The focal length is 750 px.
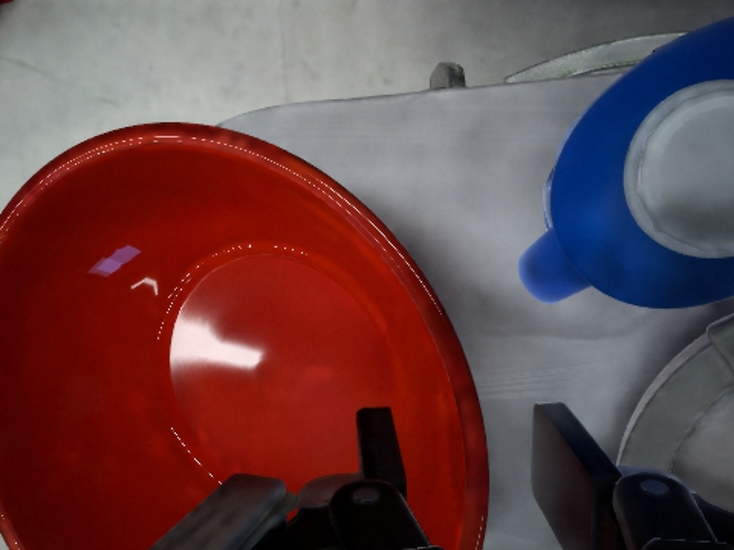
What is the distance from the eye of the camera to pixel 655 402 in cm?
21.1

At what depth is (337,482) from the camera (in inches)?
5.34

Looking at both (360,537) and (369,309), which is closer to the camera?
(360,537)

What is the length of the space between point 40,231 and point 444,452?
0.13 metres

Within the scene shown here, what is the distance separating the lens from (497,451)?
0.797ft

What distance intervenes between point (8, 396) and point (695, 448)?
204 millimetres

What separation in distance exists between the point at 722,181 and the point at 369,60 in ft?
2.06

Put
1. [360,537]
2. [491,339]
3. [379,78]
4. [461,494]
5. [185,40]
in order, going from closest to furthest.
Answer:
[360,537] < [461,494] < [491,339] < [379,78] < [185,40]

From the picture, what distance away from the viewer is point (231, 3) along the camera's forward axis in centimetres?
73.6

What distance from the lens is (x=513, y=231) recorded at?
0.754 feet

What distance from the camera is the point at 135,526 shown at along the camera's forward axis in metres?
0.24

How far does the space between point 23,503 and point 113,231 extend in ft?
0.29

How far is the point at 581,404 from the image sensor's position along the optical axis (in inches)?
9.07

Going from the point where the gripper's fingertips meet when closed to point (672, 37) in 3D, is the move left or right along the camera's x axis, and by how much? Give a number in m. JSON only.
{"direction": "right", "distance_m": 0.102}

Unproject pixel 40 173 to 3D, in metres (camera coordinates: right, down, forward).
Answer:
(-0.086, -0.027, 0.195)

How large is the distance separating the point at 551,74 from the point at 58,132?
26.68 inches

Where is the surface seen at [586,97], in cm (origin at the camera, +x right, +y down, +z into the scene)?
(6.2, -5.1, 21.6)

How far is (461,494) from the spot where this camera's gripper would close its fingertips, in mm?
14

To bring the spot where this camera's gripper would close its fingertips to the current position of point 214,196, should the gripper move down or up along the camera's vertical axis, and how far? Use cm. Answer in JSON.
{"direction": "up", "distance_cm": 6.0}

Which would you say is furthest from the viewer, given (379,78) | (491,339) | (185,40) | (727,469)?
(185,40)

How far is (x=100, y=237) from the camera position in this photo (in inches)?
8.78

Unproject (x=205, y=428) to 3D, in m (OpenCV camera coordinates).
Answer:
(-0.054, 0.052, 0.252)

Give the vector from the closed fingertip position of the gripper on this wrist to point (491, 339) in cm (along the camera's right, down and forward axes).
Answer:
(1.8, -1.7, 6.9)

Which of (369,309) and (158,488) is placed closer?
(369,309)

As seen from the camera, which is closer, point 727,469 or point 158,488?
point 727,469

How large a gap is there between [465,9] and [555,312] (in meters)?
0.49

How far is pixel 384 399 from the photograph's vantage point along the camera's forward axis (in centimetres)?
22.5
